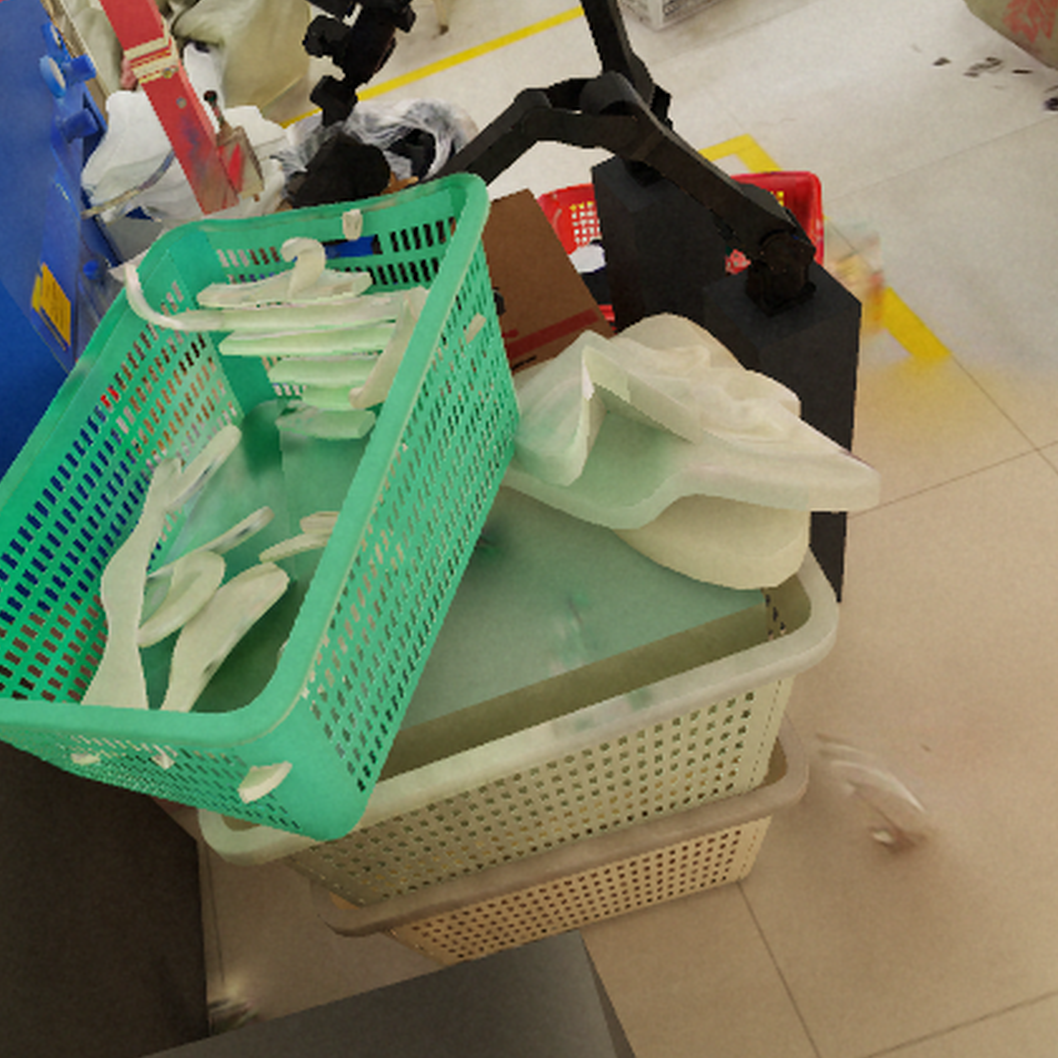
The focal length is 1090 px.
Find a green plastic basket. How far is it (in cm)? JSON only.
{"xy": [243, 658], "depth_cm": 107.7}
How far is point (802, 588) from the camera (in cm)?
101.3
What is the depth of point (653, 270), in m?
1.65
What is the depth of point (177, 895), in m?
1.73
